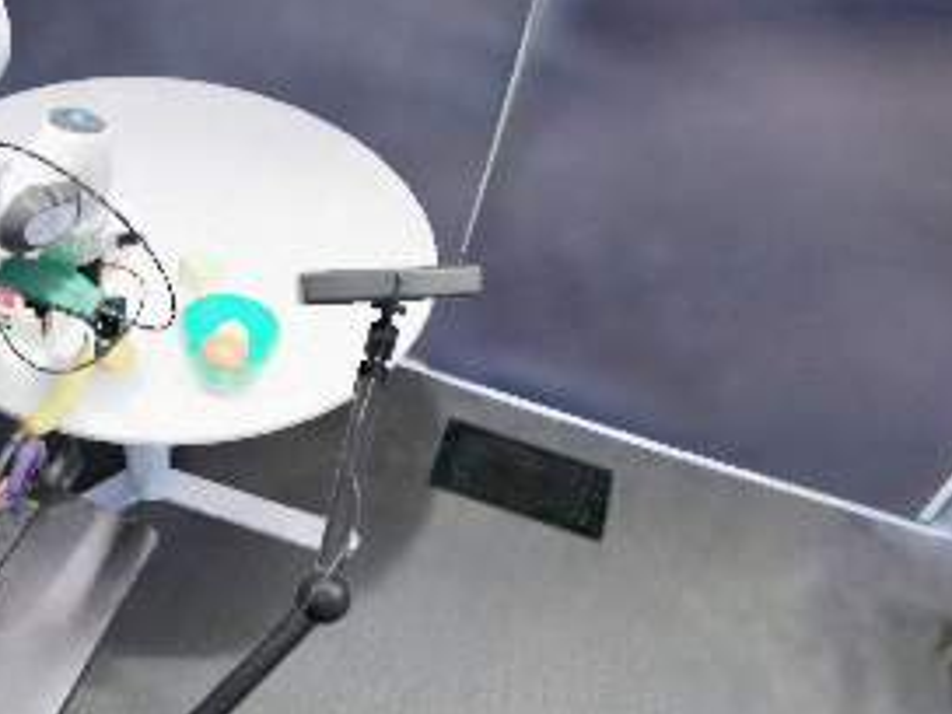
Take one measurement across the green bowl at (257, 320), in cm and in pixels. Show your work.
Physical size ≈ 14.9 cm
Opposite edges: (178, 341), (280, 341)
Size in pixels = 280 − 178 = 102 px
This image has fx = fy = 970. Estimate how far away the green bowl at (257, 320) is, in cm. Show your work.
Depth = focal length × physical size ÷ size in pixels = 970 × 14.9 ÷ 102 = 141.7 cm
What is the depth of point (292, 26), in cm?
211.6
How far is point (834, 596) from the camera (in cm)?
214.8
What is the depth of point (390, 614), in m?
1.945
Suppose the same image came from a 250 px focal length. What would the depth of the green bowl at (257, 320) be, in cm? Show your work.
Depth = focal length × physical size ÷ size in pixels = 250 × 14.9 ÷ 102 = 36.5 cm
